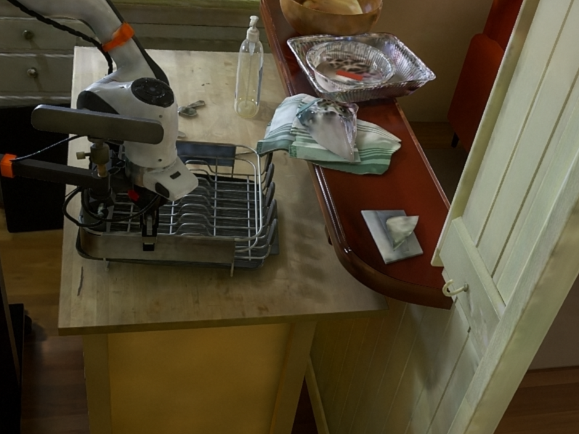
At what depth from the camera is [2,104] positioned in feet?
8.787

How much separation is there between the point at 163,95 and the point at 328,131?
1.670ft

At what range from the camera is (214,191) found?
1721 mm

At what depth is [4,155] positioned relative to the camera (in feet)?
3.701

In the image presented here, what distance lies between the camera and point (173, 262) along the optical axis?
1.516 meters

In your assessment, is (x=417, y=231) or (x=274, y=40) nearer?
(x=417, y=231)

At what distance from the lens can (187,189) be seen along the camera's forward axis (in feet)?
4.304

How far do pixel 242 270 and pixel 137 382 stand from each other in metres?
0.418

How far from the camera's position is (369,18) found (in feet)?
6.430

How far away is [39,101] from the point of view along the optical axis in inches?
106.05

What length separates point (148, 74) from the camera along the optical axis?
1.335 m

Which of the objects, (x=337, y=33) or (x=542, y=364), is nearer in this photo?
(x=337, y=33)

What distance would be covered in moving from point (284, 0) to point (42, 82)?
1.088 m

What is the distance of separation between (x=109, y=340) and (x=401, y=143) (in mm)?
787

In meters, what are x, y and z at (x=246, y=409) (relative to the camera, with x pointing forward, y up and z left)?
(1.887, -0.488, 0.110)

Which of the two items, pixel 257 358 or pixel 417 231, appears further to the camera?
pixel 257 358

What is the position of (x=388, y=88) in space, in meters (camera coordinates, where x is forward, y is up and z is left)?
(1.825, 0.314, -0.243)
